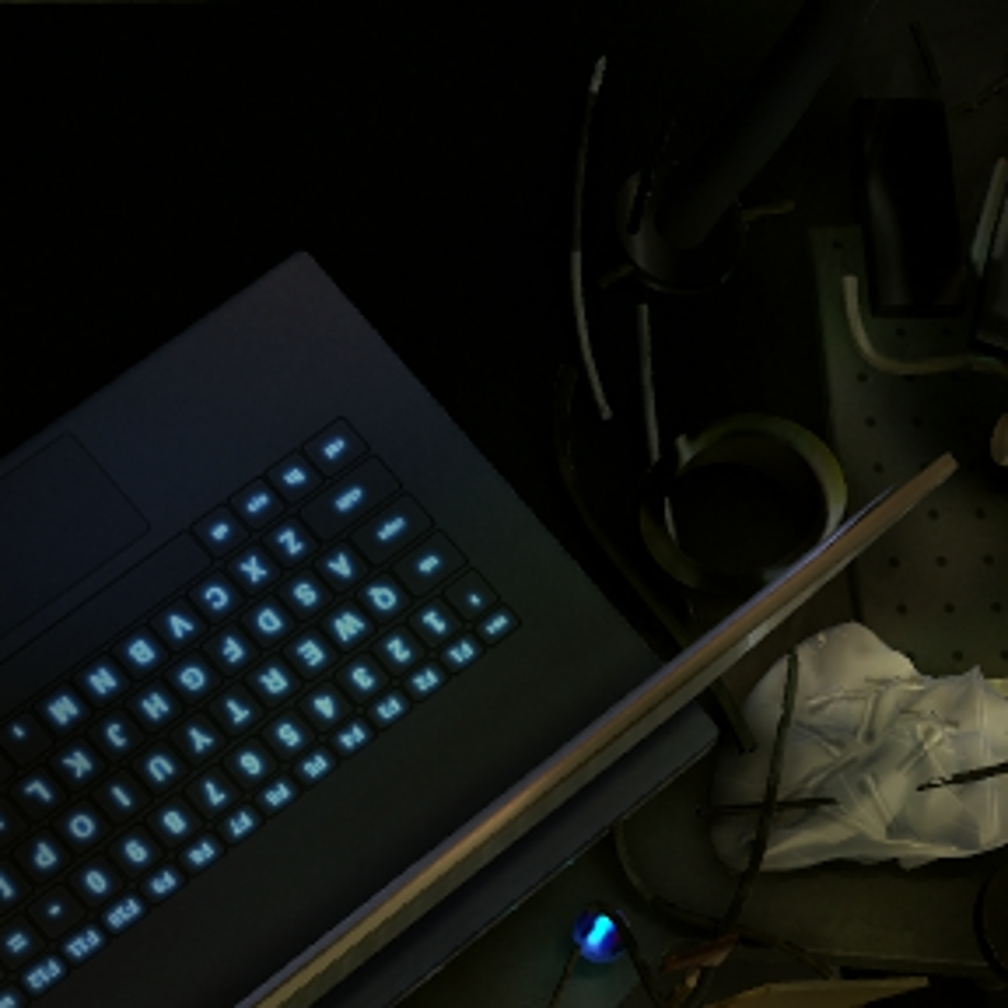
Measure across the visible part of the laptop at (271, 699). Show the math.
True size ≈ 31.3 cm
Edges: (70, 412), (452, 958)
Apparent size = √((452 − 70)² + (958 − 412)²) = 666 px
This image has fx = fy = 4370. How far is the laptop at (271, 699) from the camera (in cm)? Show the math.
Distance from the camera = focal length × true size ÷ apparent size = 4370 × 31.3 ÷ 666 = 205.4 cm
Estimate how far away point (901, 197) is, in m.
2.215
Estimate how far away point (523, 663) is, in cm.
205.6
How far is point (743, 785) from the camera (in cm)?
207.7
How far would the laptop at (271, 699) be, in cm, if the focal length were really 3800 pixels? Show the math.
Distance from the camera = focal length × true size ÷ apparent size = 3800 × 31.3 ÷ 666 = 178.6 cm
